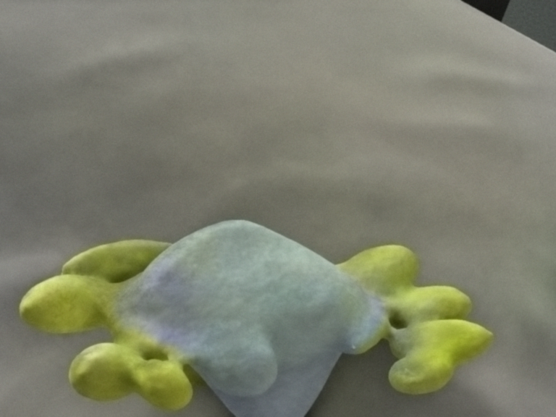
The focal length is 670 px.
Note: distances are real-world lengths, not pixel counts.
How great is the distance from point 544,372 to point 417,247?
0.07 metres

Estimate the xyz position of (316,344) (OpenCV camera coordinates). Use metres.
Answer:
(0.011, 0.038, 0.190)

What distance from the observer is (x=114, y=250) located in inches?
7.72

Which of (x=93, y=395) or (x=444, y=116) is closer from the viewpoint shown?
(x=93, y=395)

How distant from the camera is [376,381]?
233 mm

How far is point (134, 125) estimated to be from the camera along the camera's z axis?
30.4 cm

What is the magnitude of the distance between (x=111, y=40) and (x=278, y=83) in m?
0.09

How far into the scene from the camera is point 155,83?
0.32 m

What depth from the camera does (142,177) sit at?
0.28 m

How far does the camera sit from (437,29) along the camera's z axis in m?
0.38

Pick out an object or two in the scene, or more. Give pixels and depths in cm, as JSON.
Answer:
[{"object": "blue-grey yellow toy", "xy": [221, 321], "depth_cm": 17.8}]

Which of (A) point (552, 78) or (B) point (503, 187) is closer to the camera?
(B) point (503, 187)

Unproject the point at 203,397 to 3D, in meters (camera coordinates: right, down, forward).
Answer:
(-0.025, 0.063, 0.224)

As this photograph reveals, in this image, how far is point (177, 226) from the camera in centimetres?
26.8

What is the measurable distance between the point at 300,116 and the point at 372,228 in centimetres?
7.2

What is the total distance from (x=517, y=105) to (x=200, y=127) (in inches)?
6.34

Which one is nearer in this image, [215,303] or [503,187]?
[215,303]

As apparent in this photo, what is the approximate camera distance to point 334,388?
231mm
